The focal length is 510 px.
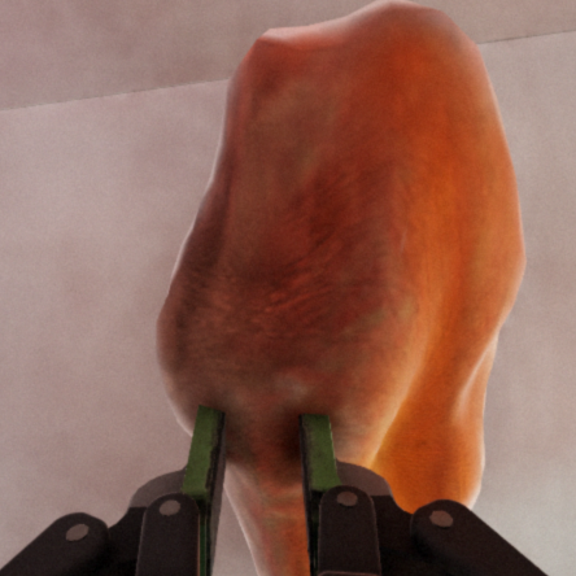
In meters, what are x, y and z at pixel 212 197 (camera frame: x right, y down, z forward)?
(-0.026, -0.031, 0.177)

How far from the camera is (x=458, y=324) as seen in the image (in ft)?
0.528

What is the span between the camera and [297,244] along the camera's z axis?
0.153 metres

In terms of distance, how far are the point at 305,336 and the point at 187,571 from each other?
0.065m

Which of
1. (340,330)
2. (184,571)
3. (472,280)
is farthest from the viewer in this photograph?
(472,280)

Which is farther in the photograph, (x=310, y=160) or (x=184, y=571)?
(x=310, y=160)

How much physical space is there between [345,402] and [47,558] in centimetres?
8.0

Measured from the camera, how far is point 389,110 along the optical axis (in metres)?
0.144

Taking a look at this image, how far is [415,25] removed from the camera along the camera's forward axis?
0.514 ft

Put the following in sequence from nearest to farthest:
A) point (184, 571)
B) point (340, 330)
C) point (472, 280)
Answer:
point (184, 571)
point (340, 330)
point (472, 280)

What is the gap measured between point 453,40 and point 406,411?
118mm

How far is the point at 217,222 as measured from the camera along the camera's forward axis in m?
0.171

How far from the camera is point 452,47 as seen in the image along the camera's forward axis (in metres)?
0.156

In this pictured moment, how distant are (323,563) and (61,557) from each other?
0.051 metres

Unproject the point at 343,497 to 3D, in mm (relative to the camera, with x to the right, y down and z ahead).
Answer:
(12, 46, 110)

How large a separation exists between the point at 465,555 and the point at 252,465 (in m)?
0.068

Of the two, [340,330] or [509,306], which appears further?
[509,306]

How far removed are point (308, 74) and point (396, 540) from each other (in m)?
0.132

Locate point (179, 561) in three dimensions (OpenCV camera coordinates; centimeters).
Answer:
(-2.1, 5.2, 9.6)

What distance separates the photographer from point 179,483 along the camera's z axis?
123 mm

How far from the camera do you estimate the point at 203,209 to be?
18.1 centimetres

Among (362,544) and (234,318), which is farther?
(234,318)

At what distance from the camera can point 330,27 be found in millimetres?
176
